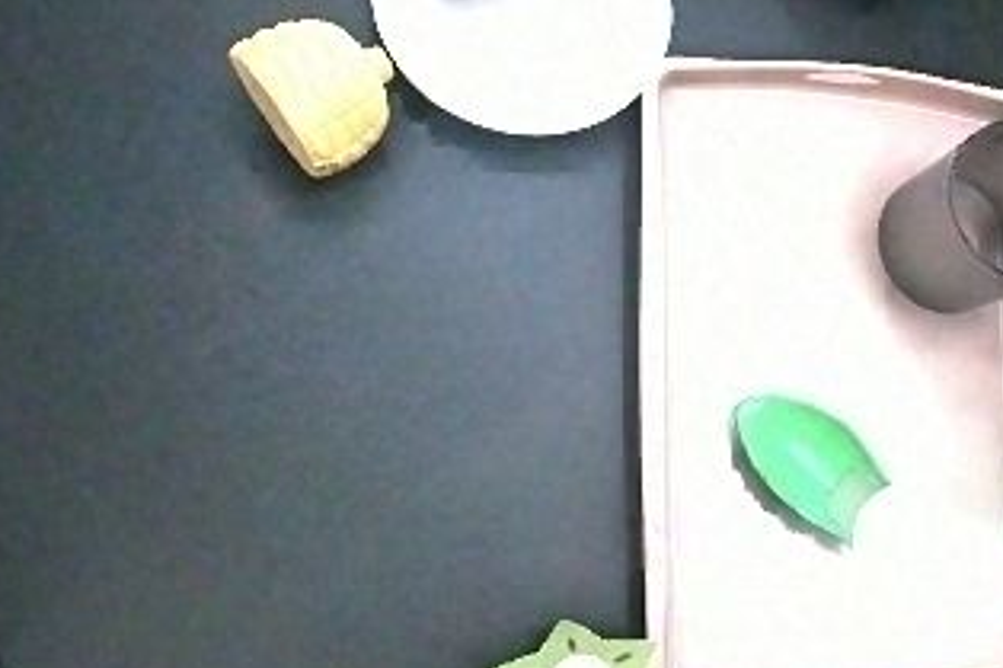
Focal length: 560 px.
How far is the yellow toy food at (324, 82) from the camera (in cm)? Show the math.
Real size ~ 3.8 cm
Edge pixels: (268, 121), (374, 48)
Apparent size = sqrt((374 - 268)**2 + (121 - 48)**2) = 129 px
Depth = focal length * real size / apparent size = 560 * 3.8 / 129 = 16.5 cm
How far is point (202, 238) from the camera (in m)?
0.174
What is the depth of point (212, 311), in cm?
17.2
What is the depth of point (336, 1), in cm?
18.8
